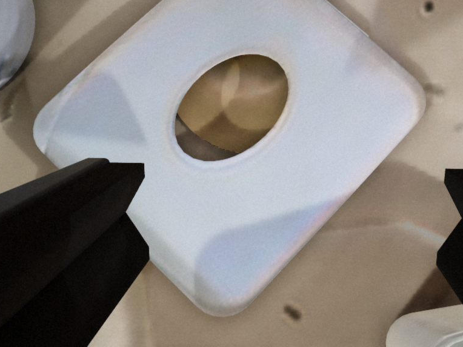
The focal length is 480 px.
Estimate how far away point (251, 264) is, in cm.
18.6
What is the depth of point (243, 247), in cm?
18.7
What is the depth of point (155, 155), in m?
0.190
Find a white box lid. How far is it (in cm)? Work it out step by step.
Location: (128, 86)
Edges: (134, 23), (330, 216)
Size in the image = √((330 − 134)² + (216 − 23)²) = 275 px
Actual size ≈ 11.7 cm
Distance = focal length × actual size ÷ size in the image = 480 × 11.7 ÷ 275 = 20.4 cm
